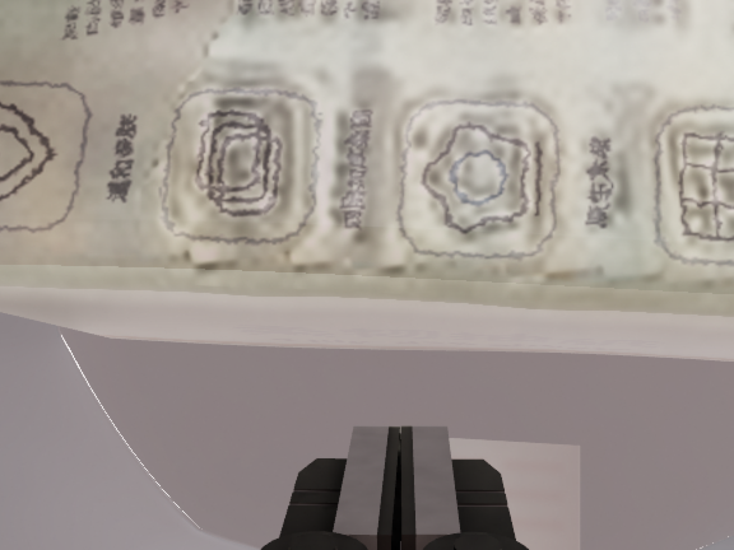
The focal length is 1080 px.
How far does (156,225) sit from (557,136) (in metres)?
0.09

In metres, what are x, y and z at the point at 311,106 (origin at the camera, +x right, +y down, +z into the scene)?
(-0.012, -0.037, 0.237)

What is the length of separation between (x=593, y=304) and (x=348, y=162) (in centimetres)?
6.1

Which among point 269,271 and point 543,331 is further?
point 543,331

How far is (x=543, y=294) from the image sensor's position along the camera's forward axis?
233mm

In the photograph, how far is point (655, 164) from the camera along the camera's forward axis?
22.8 cm

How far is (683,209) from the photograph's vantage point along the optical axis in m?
0.23

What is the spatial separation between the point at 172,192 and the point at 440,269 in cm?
6.1

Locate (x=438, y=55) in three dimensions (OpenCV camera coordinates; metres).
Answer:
(0.016, -0.048, 0.235)

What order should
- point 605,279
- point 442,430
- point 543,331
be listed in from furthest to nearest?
point 543,331
point 605,279
point 442,430

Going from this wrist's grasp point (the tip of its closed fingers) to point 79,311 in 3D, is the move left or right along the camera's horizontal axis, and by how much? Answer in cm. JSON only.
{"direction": "left", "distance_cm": 8.3}

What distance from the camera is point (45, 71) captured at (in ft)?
0.80

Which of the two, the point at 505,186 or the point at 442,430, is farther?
the point at 505,186

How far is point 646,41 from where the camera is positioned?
0.23 m

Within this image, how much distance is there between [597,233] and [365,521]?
12.0cm

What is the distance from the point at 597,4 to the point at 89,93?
0.11 m

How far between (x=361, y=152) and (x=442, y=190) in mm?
20

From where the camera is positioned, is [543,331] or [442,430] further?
[543,331]

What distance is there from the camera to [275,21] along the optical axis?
0.24 m

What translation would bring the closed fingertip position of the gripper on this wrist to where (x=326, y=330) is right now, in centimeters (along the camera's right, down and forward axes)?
(-1.6, -1.6, 17.1)

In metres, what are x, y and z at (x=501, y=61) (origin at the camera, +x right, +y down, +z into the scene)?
(0.029, -0.046, 0.234)

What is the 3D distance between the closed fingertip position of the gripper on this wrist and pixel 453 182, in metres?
0.10

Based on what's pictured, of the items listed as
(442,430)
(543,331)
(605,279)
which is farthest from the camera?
(543,331)

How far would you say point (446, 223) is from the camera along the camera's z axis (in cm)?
23.0

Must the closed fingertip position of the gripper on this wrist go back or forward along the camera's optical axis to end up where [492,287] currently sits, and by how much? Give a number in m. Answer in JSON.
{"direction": "forward", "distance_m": 0.080}

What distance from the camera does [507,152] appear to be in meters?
0.23

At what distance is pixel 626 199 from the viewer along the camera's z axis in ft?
0.74
